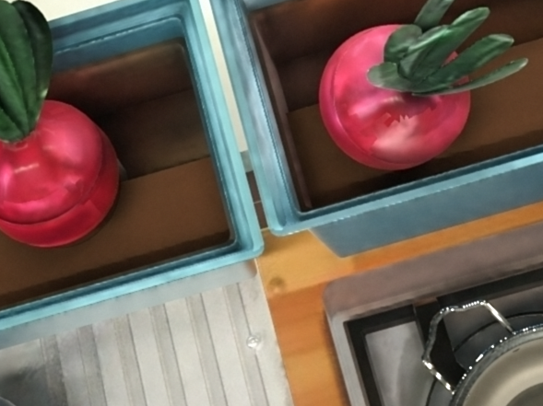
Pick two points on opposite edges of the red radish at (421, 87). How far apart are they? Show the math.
Real span ≈ 4.5 cm
Edge pixels: (372, 27), (459, 133)
Span in pixels = √((459 − 372)² + (133 − 27)²) = 137 px
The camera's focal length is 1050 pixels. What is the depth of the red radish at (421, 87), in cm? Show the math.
Depth = focal length × real span / span in pixels = 1050 × 4.5 / 137 = 34.5 cm
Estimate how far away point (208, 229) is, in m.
0.385
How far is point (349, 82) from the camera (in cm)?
34.5
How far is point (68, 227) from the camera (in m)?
0.365
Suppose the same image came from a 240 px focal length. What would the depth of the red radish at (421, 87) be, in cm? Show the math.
Depth = focal length × real span / span in pixels = 240 × 4.5 / 137 = 7.9 cm
